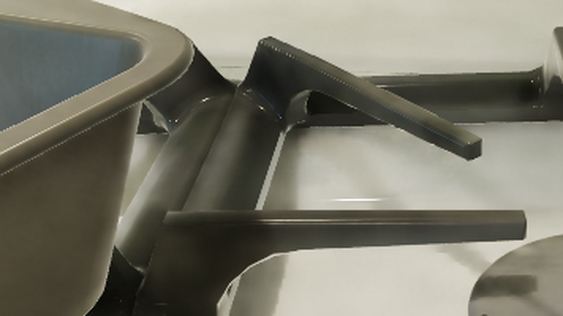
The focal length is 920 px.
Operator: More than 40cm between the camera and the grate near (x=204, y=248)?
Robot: no
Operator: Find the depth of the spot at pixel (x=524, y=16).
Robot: 38.5cm
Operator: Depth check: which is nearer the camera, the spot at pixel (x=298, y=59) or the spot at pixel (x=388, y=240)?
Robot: the spot at pixel (x=388, y=240)
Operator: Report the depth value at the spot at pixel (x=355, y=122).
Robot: 31.5cm
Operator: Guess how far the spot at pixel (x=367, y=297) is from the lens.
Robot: 26.8cm
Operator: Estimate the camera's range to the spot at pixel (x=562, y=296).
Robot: 20.6cm
